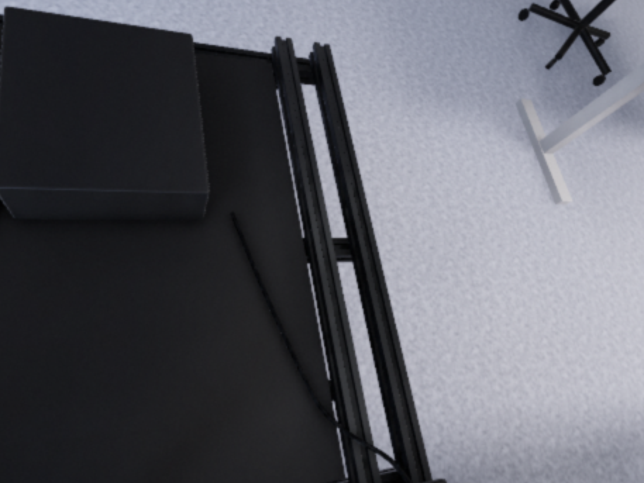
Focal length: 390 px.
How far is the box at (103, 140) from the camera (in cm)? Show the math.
Real size ~ 26.9 cm
Opposite edges: (98, 219), (112, 22)
Size in pixels = sqrt((112 - 98)**2 + (219 - 22)**2) = 197 px
Depth = focal length * real size / size in pixels = 390 * 26.9 / 197 = 53.3 cm
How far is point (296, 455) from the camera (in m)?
0.484
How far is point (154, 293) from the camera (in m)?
0.498
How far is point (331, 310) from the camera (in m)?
0.534
